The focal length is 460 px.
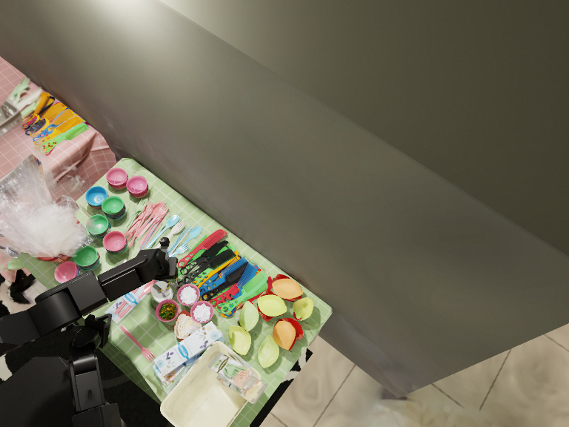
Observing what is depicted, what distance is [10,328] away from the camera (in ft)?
3.870

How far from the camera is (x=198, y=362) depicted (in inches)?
55.45

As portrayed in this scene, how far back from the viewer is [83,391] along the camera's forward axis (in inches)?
50.96

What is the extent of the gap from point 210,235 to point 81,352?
1.911 feet

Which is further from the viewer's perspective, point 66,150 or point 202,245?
point 66,150

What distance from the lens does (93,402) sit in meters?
1.293

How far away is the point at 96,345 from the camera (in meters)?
1.420

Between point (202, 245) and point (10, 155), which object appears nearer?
point (202, 245)

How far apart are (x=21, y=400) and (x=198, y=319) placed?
648 millimetres

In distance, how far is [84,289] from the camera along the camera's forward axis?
51.18 inches

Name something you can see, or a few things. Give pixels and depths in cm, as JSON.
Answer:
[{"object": "blue comb", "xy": [250, 273], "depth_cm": 164.3}, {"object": "red comb", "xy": [215, 237], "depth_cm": 170.6}]

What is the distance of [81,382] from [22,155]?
1005mm

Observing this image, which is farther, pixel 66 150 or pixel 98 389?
pixel 66 150

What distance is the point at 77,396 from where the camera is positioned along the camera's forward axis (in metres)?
1.288

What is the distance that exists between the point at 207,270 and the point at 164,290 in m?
0.170

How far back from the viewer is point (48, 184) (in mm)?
1860

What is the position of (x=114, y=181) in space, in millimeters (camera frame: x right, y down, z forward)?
(-655, -124, 1771)

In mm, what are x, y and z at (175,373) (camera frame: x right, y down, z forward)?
(-344, 509, 1459)
